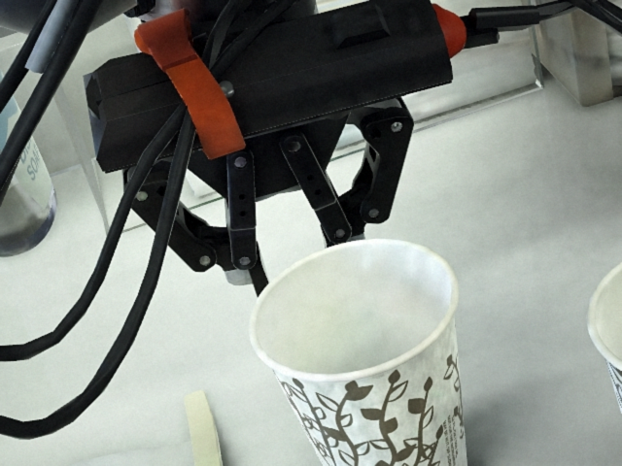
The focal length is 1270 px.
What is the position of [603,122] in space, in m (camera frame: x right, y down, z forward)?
(0.184, -0.070, 0.799)

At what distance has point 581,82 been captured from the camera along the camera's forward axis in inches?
31.70

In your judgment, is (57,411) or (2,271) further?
(2,271)

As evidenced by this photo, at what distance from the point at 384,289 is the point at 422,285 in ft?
0.068

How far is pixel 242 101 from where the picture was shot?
45.8 centimetres

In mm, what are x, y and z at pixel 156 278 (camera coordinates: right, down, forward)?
(-53, 16, 435)

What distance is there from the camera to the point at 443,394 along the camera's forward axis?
527 mm

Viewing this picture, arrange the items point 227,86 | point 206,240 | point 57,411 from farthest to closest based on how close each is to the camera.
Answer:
point 206,240 > point 227,86 > point 57,411

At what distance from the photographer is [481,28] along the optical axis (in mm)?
473

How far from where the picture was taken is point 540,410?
614mm

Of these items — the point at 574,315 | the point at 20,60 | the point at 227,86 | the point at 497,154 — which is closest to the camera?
the point at 20,60

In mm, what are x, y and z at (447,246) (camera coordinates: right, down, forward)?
(79, 8, 736)

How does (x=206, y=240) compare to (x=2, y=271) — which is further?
(x=2, y=271)

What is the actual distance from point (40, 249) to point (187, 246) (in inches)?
10.85

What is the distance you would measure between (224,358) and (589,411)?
0.206 metres

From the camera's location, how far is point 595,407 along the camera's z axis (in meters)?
0.607

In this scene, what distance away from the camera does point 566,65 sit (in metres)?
0.819

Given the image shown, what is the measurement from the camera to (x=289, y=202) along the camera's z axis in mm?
813

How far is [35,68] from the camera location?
0.339 m

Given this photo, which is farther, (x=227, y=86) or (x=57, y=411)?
(x=227, y=86)

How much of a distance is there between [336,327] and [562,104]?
0.318m

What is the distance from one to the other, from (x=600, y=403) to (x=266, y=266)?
9.24 inches

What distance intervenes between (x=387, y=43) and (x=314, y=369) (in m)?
0.179
